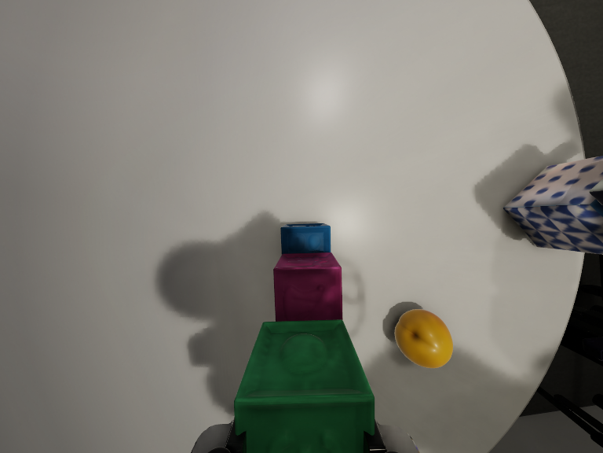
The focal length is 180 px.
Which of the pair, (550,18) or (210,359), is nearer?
(210,359)

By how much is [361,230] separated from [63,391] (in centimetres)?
49.7

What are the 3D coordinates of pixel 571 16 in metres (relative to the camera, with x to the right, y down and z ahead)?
(1.324, -1.027, 0.895)

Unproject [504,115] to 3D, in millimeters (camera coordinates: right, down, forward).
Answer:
(260, -142, 234)

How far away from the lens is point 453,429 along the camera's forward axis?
0.264 meters

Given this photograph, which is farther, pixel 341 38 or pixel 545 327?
pixel 545 327

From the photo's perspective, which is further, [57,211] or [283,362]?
[57,211]

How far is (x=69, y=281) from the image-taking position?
259mm

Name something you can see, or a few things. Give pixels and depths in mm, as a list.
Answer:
- green block (318, 364): 89 mm
- yellow sphere (415, 336): 211 mm
- blue block (308, 233): 197 mm

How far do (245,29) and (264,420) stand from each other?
36.9 cm

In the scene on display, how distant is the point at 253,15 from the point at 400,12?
183mm

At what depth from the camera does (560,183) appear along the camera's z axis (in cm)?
20.2

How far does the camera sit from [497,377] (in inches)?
10.14

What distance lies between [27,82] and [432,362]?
610 mm

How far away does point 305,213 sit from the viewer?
0.247 m

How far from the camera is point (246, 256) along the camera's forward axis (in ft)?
0.828

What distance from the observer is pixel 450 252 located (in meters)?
0.247

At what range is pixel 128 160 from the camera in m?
0.246
